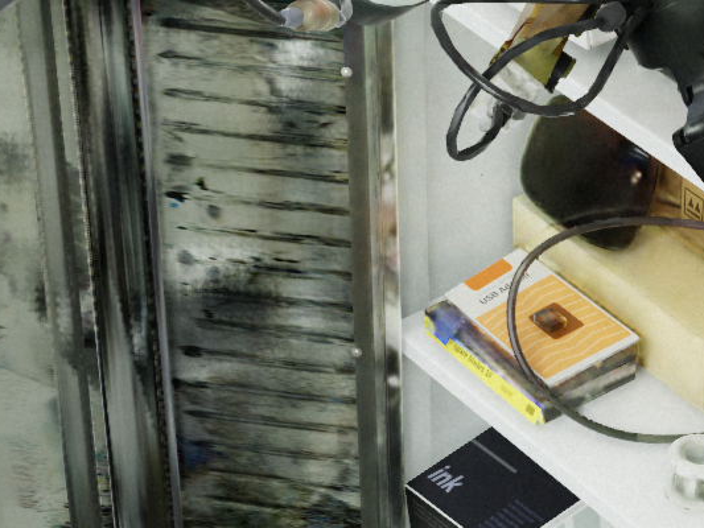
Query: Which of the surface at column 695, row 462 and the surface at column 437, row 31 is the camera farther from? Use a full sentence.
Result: Between the surface at column 695, row 462 and the surface at column 437, row 31, the one lying at greater depth is the surface at column 695, row 462.
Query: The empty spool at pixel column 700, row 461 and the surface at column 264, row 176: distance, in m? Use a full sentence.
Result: The segment joining the empty spool at pixel column 700, row 461 and the surface at column 264, row 176 has a length of 0.36m.
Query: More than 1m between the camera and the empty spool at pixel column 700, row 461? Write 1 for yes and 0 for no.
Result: 1
